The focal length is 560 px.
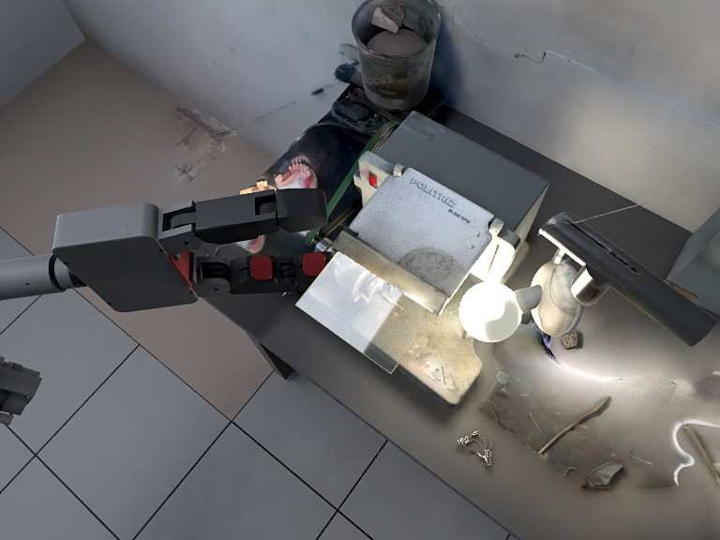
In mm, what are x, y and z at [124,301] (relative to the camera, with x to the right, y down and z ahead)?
(-304, 41, 716)

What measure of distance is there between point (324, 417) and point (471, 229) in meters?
1.062

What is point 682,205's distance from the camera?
3.290 ft

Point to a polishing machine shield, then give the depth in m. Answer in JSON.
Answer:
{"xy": [397, 263], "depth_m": 0.712}

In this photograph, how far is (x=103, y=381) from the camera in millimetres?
1710

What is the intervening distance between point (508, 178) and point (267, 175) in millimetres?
539

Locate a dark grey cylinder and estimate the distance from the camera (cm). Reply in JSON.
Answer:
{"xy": [640, 282], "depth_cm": 64.7}

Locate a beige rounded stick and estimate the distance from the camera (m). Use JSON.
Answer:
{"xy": [691, 433], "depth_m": 0.873}

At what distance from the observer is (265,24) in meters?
1.409

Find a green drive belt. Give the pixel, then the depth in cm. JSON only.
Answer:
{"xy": [374, 141], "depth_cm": 88.8}

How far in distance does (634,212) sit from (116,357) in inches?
59.28

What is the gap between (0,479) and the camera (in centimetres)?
160.1

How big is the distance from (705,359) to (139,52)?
6.814 ft

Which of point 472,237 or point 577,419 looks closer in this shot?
point 472,237

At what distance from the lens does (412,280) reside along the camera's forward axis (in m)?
0.698

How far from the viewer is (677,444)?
87.6 centimetres

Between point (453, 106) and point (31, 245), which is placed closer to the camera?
point (453, 106)

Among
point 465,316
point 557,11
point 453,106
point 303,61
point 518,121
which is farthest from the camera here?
point 303,61

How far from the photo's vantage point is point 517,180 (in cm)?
78.9

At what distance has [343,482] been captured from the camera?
154.4 centimetres

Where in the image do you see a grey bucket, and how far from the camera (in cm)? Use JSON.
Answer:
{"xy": [382, 52], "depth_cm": 103.4}

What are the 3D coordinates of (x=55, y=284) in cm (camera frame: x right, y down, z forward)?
(-36.7, 1.8, 66.9)
